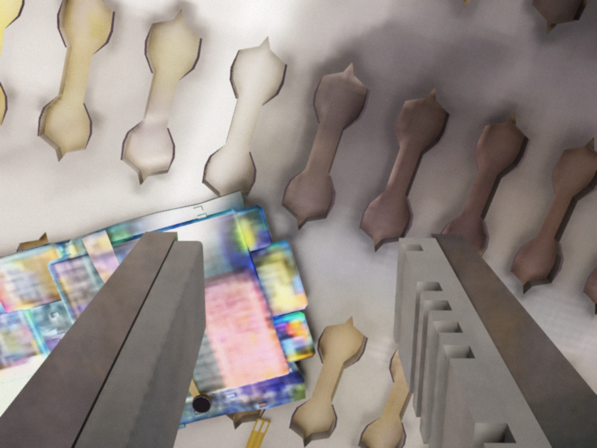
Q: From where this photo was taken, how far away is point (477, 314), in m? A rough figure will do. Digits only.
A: 0.06
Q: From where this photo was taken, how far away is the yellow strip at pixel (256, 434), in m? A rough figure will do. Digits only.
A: 0.14
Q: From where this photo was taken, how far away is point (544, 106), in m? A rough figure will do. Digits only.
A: 0.12
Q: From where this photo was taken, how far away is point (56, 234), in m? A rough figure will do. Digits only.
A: 0.13
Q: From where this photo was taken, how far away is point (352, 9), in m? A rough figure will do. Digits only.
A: 0.11
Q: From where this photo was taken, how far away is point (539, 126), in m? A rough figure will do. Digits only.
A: 0.12
